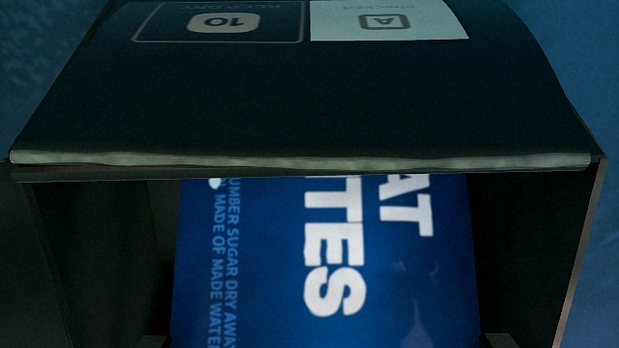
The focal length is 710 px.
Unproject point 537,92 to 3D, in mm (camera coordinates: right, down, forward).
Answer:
(43, -15, 132)

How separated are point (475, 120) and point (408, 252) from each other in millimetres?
32

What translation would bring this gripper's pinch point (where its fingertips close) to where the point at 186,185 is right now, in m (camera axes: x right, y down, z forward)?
(-0.030, -0.041, 0.005)

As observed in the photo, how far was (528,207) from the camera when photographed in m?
0.16

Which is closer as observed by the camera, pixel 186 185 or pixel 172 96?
pixel 172 96

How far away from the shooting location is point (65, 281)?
0.14m

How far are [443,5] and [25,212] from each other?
0.357 ft

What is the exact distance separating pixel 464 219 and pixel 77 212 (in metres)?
0.08

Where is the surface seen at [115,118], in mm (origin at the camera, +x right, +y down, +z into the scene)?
(-34, -10, 125)

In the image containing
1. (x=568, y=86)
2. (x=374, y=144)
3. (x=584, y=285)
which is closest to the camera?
(x=374, y=144)

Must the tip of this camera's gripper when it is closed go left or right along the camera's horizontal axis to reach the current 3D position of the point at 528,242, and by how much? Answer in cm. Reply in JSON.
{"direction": "right", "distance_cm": 4.7}

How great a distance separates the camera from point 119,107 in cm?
12.8

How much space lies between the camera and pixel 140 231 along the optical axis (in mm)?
211

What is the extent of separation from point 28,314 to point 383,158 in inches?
2.95

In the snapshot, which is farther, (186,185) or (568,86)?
(568,86)

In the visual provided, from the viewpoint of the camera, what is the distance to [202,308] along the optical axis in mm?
141

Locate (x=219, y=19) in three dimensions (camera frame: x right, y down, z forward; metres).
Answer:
(-0.021, -0.036, 0.165)

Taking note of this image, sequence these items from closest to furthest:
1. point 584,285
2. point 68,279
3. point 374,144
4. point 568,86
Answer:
point 374,144 → point 68,279 → point 568,86 → point 584,285

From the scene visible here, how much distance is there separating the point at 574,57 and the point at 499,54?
7.0cm

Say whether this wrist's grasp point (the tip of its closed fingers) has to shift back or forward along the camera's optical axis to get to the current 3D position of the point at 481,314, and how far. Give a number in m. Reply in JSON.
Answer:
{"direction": "forward", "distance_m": 0.064}

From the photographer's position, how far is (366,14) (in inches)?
6.61

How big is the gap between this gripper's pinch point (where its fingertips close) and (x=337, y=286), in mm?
22

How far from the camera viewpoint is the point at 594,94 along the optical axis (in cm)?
20.9

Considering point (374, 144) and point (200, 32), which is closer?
point (374, 144)

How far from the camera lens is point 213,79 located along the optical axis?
0.448ft

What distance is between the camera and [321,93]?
13.3cm
